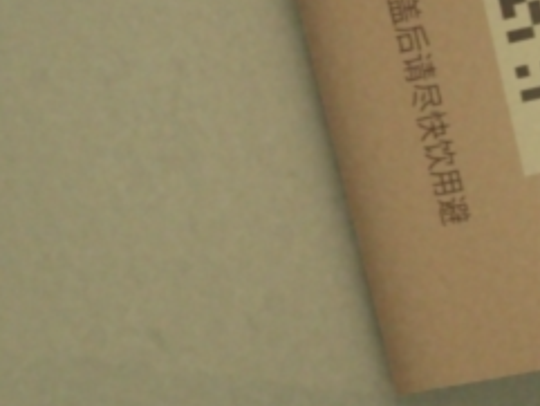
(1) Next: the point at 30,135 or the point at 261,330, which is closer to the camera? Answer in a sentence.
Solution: The point at 30,135 is in front.
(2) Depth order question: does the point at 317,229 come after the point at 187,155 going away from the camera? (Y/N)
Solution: Y
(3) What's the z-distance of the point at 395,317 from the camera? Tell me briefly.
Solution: 0.181 m or so.
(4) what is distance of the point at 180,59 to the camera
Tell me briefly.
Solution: Roughly 0.149 m from the viewpoint.
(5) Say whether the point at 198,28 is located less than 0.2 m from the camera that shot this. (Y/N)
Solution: Y
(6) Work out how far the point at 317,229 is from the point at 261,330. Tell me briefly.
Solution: approx 0.022 m
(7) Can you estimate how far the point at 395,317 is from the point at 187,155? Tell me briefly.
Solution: roughly 0.053 m
